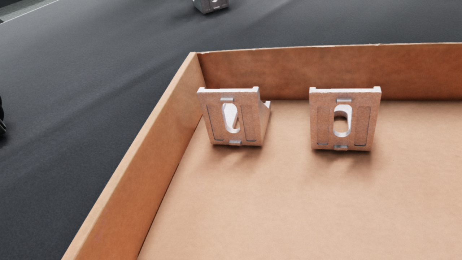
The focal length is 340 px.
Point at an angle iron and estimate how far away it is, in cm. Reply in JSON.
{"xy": [322, 138], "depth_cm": 19.5}
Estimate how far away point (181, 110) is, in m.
0.21
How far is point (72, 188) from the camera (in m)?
0.21
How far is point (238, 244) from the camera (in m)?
0.16
